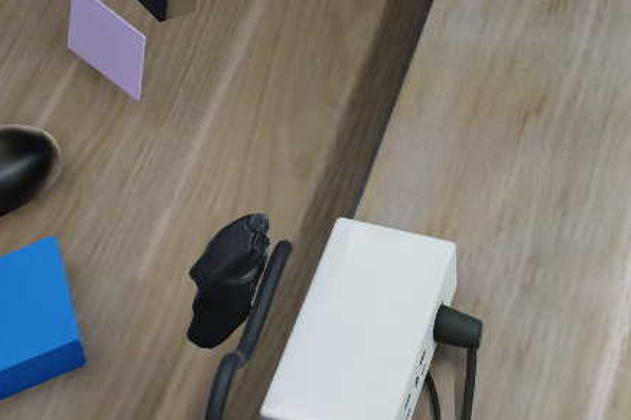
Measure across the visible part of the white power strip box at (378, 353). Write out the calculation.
Real size ≈ 7.9 cm
Endpoints: (294, 324), (427, 370)
Apparent size = √((427 - 294)² + (370 - 324)²) = 141 px
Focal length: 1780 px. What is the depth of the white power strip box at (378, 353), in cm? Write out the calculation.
Distance = focal length · real size / apparent size = 1780 · 7.9 / 141 = 99.7 cm
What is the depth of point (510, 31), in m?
1.176
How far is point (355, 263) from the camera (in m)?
1.008
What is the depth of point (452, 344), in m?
1.009
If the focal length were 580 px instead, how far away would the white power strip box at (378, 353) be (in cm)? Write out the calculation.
Distance = focal length · real size / apparent size = 580 · 7.9 / 141 = 32.5 cm
